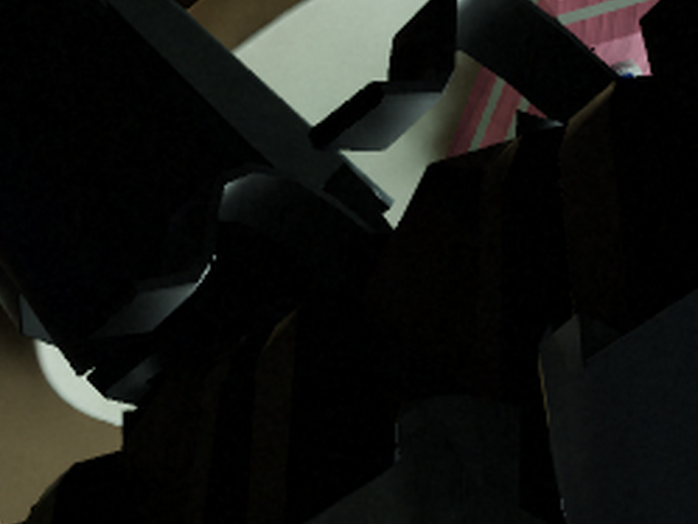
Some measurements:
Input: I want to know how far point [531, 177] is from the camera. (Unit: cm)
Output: approx. 8.8 centimetres
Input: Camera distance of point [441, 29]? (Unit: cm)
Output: approx. 10.3 centimetres
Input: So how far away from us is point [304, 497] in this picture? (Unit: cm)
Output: approx. 8.8 centimetres
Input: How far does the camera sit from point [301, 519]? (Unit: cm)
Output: approx. 8.7 centimetres
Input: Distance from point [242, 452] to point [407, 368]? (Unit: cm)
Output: approx. 1.1 centimetres
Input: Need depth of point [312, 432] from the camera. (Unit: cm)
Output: approx. 9.1 centimetres
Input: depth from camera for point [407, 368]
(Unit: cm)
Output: approx. 9.0 centimetres
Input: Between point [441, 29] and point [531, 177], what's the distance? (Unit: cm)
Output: approx. 1.7 centimetres
